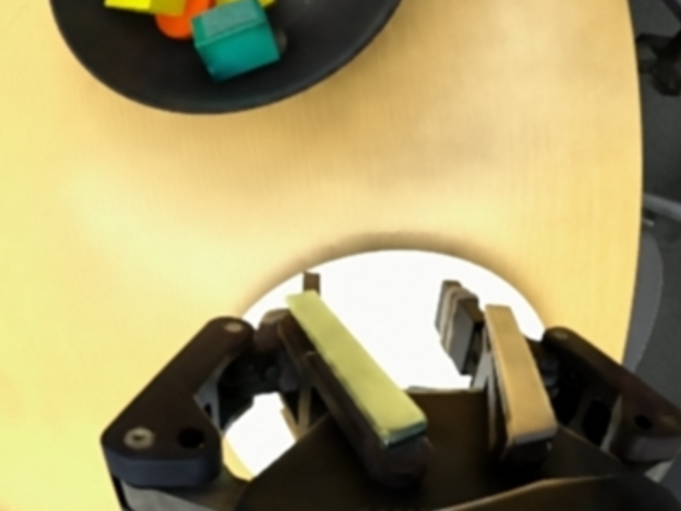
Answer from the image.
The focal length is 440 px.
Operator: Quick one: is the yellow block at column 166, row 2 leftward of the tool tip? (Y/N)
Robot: Y
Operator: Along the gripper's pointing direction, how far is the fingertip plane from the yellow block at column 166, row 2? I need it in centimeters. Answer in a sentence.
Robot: The axial distance from the jaws to the yellow block at column 166, row 2 is 5.8cm.
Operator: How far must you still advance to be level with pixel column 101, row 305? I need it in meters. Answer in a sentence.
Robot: Only counting the approach direction, pixel column 101, row 305 is forward of the fingertip plane by 0.098m.
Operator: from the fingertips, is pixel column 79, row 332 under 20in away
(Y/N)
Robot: Y
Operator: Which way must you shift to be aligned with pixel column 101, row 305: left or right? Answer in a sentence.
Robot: To reach pixel column 101, row 305, the hand has to go left.
